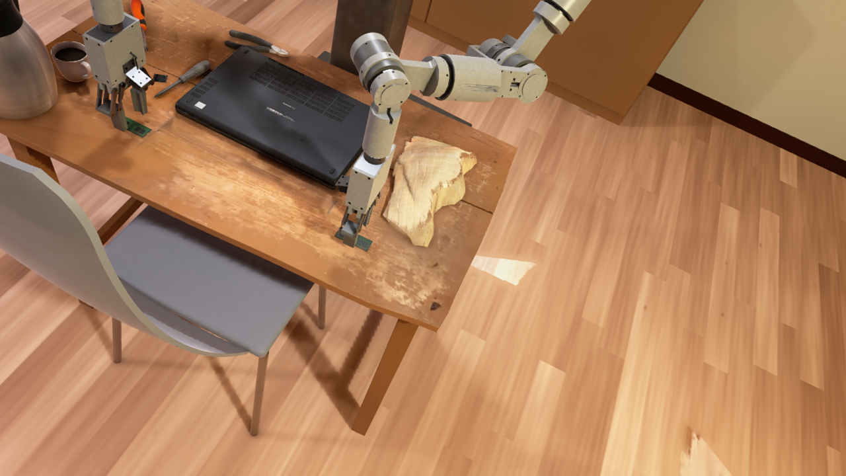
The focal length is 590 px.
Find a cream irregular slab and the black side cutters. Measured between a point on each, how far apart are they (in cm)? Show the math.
Cream irregular slab: at (441, 180), depth ≈ 123.7 cm
Black side cutters: at (271, 49), depth ≈ 141.3 cm
Difference in the image plane ≈ 51.7 cm
Depth difference = 141.3 - 123.7 = 17.6 cm
Straight-line distance = √(difference in the image plane² + depth difference²) = √(51.7² + 17.6²) = 54.6 cm
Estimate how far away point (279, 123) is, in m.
1.251
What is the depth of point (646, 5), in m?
2.425
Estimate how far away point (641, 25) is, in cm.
248.8
